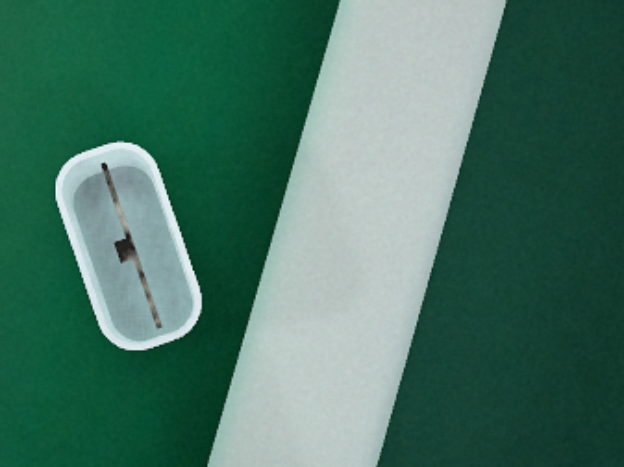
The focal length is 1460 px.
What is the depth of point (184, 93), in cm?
37.7
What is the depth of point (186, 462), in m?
0.373
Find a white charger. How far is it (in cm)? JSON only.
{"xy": [104, 186], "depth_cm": 37.0}
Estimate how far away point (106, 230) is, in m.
0.369
